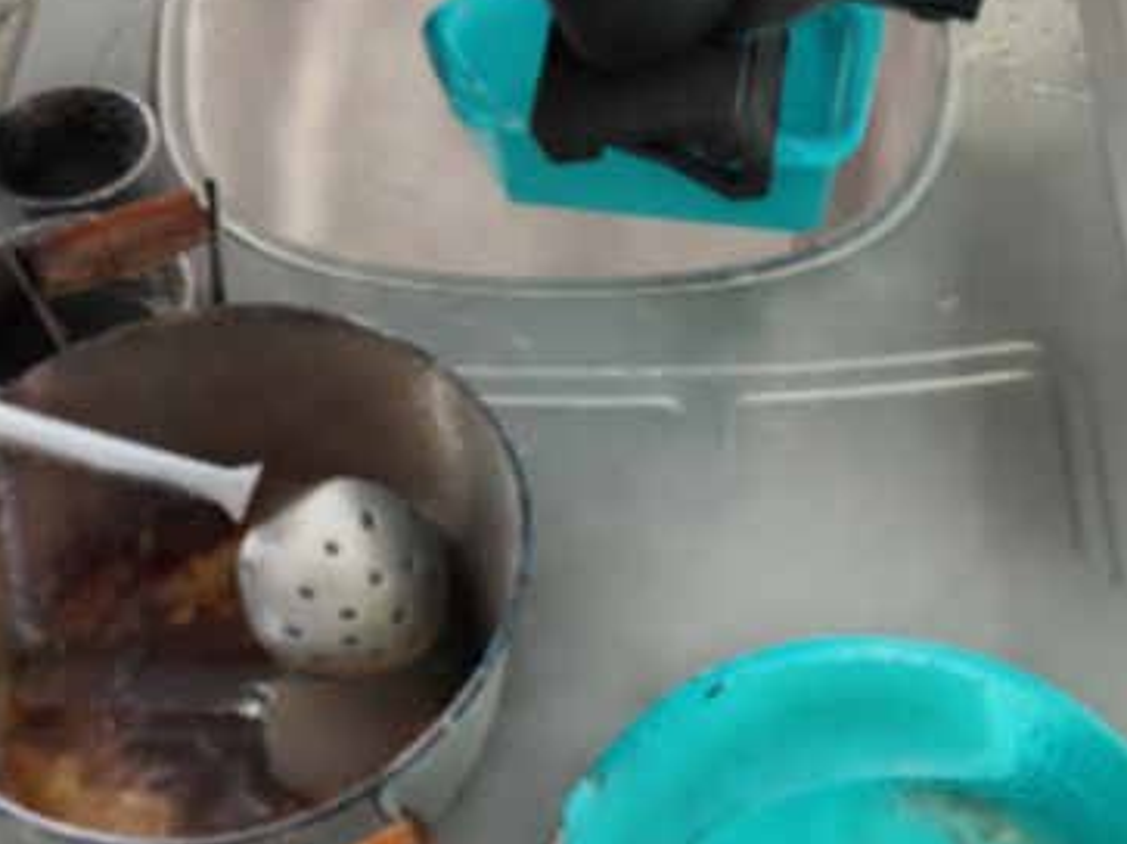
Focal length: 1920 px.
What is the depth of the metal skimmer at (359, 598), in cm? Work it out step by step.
Physical size ≈ 6.6 cm
Edges: (267, 506), (415, 654)
Apparent size = sqrt((415 - 267)^2 + (654 - 506)^2) = 209 px
Depth = focal length * physical size / apparent size = 1920 * 6.6 / 209 = 60.6 cm
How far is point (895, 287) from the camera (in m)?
0.716
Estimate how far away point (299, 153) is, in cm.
91.2
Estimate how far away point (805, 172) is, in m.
0.647
